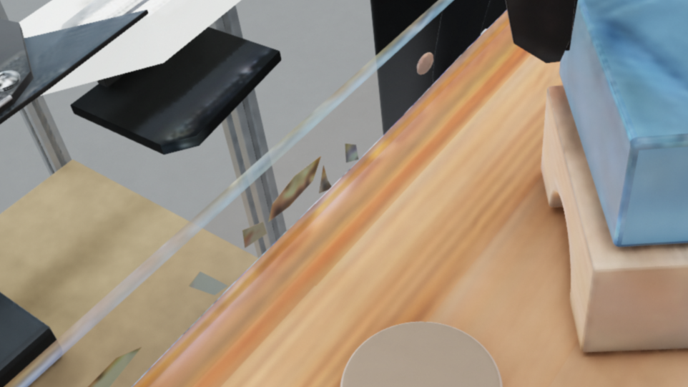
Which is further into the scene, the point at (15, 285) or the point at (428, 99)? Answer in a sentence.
The farther one is the point at (15, 285).
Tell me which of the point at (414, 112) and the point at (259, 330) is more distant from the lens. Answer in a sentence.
The point at (414, 112) is more distant.
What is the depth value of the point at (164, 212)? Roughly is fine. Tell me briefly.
Estimated at 77 centimeters.
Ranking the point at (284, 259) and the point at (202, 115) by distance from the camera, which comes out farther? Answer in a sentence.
The point at (202, 115) sits farther back.
